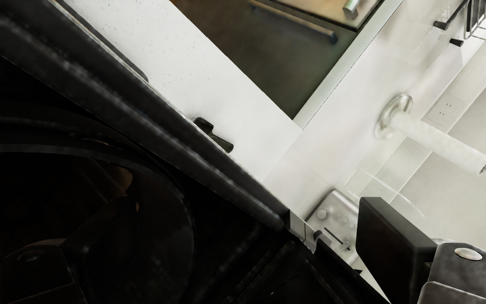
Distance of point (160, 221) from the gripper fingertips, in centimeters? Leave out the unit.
4.2

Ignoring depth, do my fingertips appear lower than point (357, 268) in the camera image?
no

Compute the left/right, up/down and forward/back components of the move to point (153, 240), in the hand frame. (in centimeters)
4.3 to the left, 2.3 down and 1.9 forward

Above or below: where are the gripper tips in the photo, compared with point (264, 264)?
above

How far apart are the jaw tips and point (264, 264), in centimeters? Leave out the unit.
5.1

